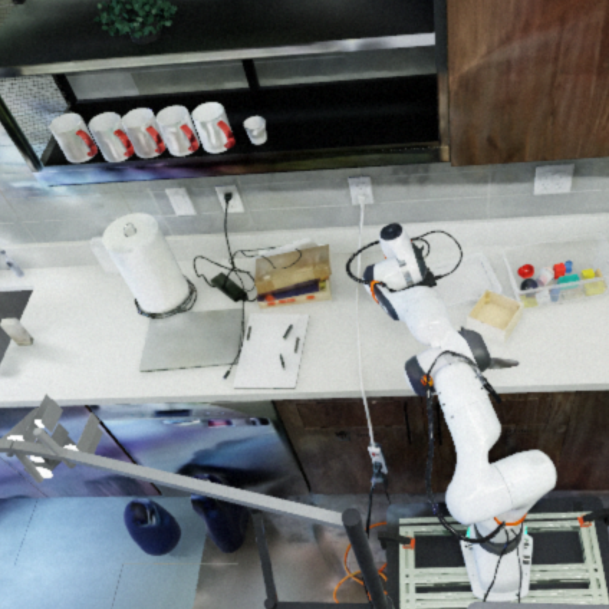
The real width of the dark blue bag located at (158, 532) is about 0.5 feet.
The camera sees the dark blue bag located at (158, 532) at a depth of 8.2 feet.
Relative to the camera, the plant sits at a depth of 4.8 feet.
